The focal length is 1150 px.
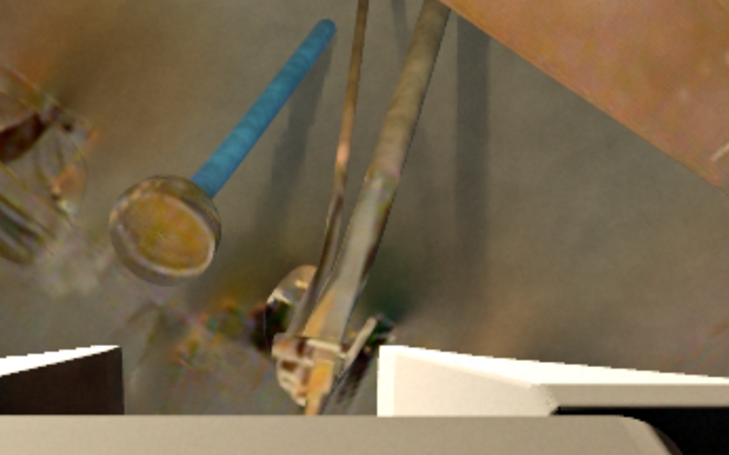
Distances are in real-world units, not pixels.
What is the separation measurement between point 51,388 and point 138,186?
84.7 cm

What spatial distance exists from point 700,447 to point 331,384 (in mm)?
681

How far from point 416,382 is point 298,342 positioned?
647 millimetres

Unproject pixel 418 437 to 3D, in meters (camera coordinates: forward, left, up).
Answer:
(0.079, -0.004, -0.014)

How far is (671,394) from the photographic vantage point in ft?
0.28

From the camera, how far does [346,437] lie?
0.257 feet

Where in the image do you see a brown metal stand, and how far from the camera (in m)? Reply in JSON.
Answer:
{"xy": [312, 369], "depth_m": 0.763}

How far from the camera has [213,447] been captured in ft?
0.25

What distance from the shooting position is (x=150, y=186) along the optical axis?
938mm

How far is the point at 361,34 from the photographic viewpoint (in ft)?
3.59

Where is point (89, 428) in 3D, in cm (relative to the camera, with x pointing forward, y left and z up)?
(7.7, 1.9, -1.4)

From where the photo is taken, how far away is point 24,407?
10.0 cm

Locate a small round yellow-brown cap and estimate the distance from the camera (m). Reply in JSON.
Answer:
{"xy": [159, 228], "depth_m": 0.950}

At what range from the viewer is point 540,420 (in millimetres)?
81

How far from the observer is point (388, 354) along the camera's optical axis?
0.485 ft

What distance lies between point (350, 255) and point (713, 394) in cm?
78.2
